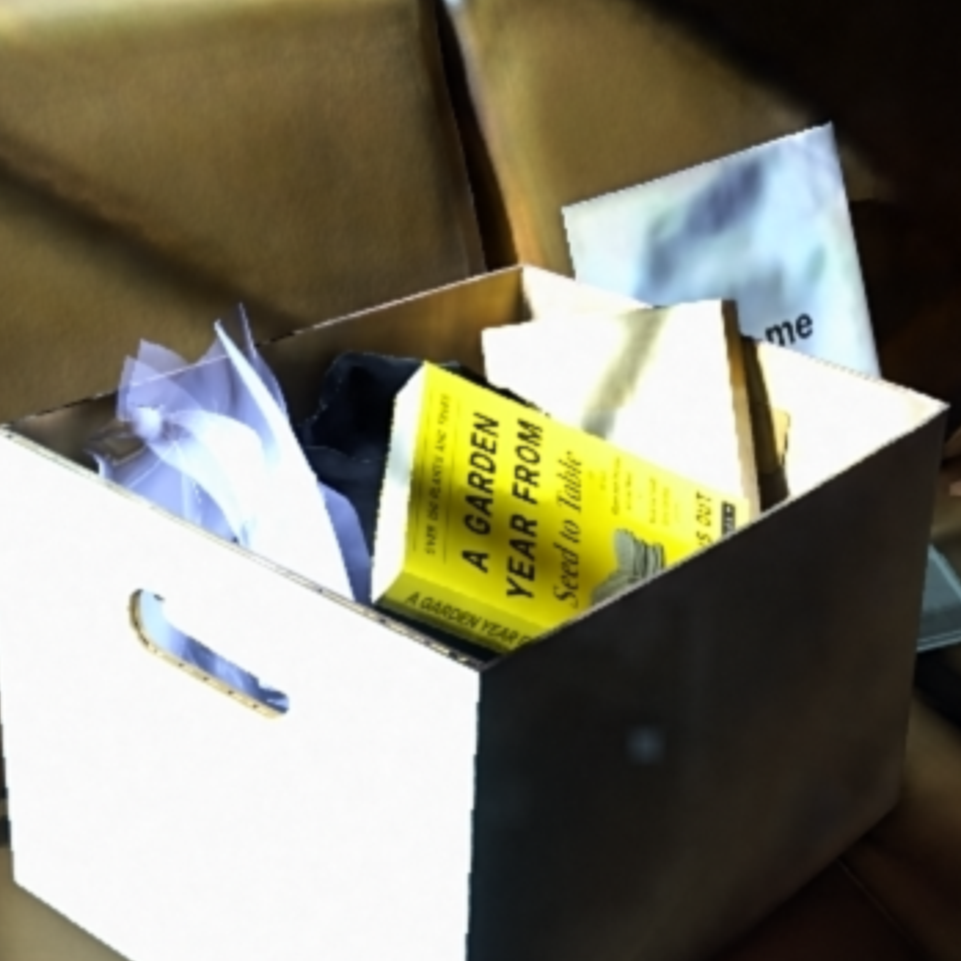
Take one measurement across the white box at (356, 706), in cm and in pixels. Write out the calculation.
True size ≈ 48.7 cm
Endpoints: (2, 737), (916, 659)
Size in the image = √((916 − 2)² + (737 − 659)²) = 917 px
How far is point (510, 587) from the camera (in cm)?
88.5
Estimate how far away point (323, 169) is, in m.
1.083
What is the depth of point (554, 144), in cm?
118.6
